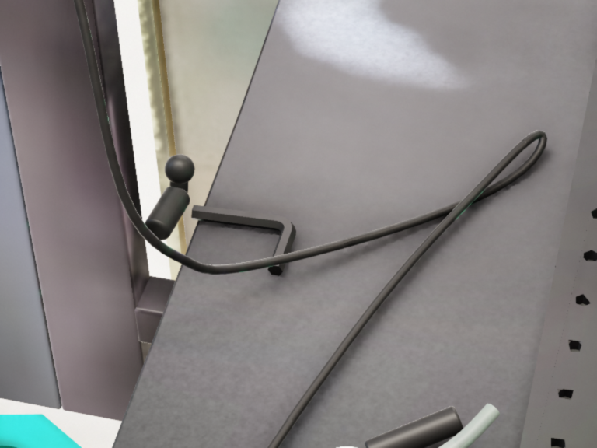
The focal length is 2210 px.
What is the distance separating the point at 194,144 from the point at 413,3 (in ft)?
2.323

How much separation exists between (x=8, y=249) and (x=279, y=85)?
0.503ft

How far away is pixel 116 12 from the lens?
7.114ft

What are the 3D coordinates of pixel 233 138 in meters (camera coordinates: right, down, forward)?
(-0.029, -0.038, 0.984)

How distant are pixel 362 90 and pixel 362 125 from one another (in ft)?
0.077

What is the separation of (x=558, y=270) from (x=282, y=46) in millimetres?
198

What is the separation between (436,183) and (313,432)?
14.8 centimetres

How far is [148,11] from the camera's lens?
1.646 meters

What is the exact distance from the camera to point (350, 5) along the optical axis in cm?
104.6

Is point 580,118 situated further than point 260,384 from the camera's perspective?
Yes

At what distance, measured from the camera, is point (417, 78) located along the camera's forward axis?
100.7 centimetres

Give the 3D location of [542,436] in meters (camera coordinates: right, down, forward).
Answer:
(0.093, 0.081, 0.839)

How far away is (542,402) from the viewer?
0.851 m

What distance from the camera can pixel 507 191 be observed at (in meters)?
0.952

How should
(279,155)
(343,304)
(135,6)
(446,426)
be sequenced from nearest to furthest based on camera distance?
(446,426) → (343,304) → (279,155) → (135,6)

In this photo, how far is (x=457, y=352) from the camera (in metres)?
0.887

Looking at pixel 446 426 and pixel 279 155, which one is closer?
pixel 446 426

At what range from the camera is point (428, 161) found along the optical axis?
967 mm

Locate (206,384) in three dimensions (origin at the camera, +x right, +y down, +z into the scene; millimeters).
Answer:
(-37, 64, 881)

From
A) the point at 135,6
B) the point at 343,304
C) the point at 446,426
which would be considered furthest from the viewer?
the point at 135,6

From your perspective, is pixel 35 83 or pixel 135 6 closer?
pixel 35 83

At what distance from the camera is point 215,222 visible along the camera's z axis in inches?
37.17

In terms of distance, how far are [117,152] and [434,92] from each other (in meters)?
0.180
